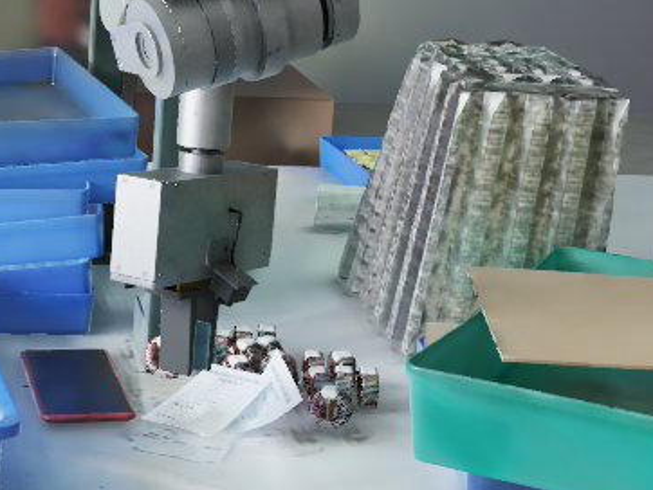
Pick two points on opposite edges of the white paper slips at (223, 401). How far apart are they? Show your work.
True size ≈ 10.5 cm
Edges: (177, 426), (287, 369)
Apparent size = √((287 − 177)² + (426 − 369)²) = 124 px
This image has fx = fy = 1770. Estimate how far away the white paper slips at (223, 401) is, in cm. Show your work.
Distance from the camera = focal length × true size ÷ apparent size = 1770 × 10.5 ÷ 124 = 149.9 cm
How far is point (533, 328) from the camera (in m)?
1.410
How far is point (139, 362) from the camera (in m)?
1.622
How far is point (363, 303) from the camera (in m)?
1.844
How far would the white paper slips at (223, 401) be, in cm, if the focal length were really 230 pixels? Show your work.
Distance from the camera = focal length × true size ÷ apparent size = 230 × 10.5 ÷ 124 = 19.5 cm
